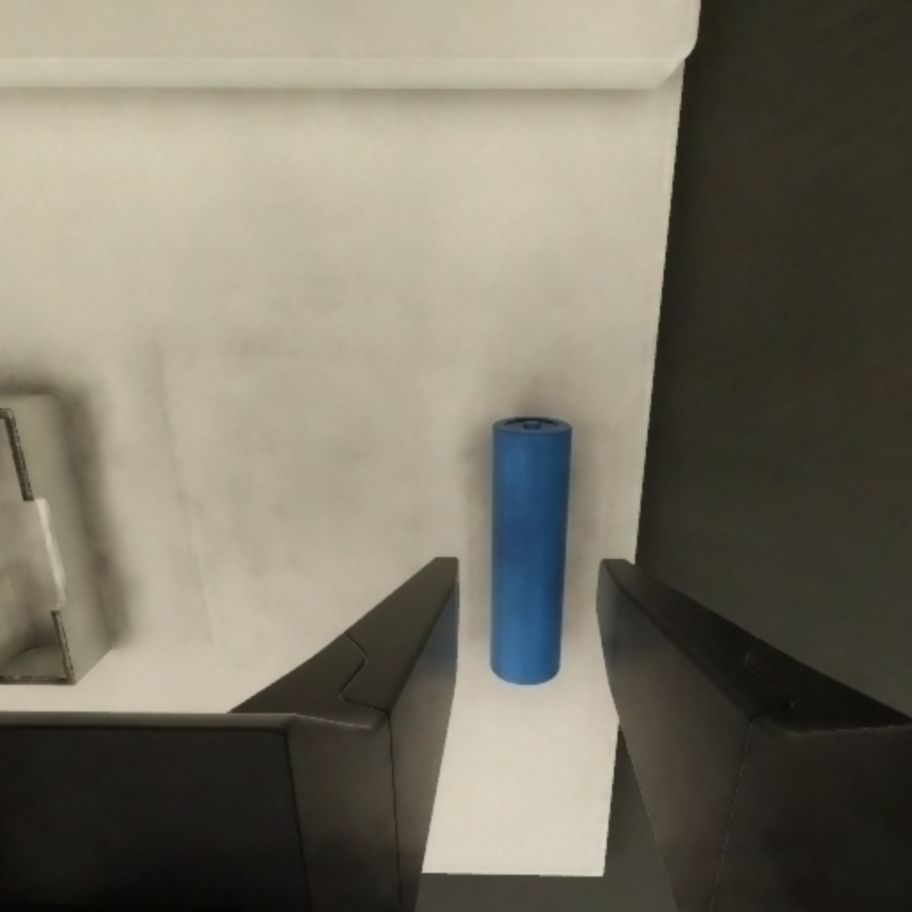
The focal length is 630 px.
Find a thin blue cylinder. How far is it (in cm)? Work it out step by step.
Position in the image: (536, 581)
Edges: (528, 684), (532, 417)
Size in the image = √((532 - 528)² + (684 - 417)²) = 267 px
True size ≈ 5.0 cm
Distance from the camera = focal length × true size / size in the image = 630 × 5.0 / 267 = 11.8 cm
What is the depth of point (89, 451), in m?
0.121
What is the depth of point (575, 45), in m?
0.087
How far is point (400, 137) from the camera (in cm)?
10.3
